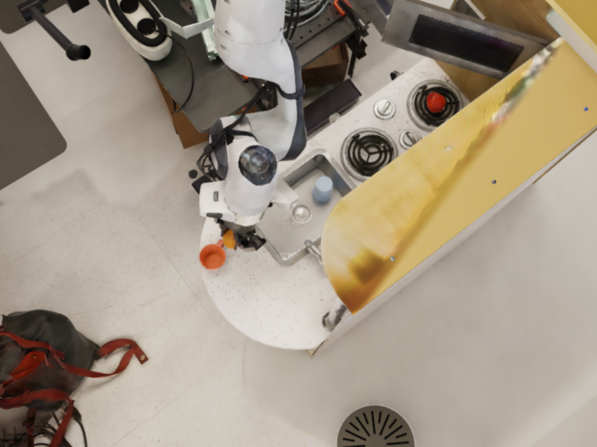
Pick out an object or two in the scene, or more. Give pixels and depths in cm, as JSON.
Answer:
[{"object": "dark grey bag", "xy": [46, 352], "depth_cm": 186.1}, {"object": "blue cup", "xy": [322, 189], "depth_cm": 170.2}, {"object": "headset", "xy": [138, 17], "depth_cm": 156.5}, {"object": "orange cup", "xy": [214, 252], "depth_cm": 164.9}, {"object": "grey rectangular panel", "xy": [413, 18], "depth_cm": 142.5}]

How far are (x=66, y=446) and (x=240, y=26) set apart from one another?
1.414 meters

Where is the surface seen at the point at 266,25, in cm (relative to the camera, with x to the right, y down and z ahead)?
(-4.8, -29.9, 112.4)

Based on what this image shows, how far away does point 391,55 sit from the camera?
242.8 cm

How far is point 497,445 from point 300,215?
93.9cm

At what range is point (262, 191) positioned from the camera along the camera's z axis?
1287 millimetres

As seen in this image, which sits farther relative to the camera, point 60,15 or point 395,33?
point 60,15

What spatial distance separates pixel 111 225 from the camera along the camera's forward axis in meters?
2.235

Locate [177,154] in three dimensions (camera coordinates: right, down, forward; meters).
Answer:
(-0.373, -0.213, 2.303)

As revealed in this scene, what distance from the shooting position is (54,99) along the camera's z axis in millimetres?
2328

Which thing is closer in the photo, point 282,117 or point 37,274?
point 282,117

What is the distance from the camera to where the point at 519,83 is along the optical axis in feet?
4.369

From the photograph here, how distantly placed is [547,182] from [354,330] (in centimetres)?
77.4

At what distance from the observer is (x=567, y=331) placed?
7.303 ft

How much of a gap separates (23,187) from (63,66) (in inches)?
16.25

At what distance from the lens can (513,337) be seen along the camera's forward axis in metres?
2.213

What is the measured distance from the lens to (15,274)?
218.3 centimetres

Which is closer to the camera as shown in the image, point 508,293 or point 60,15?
point 508,293
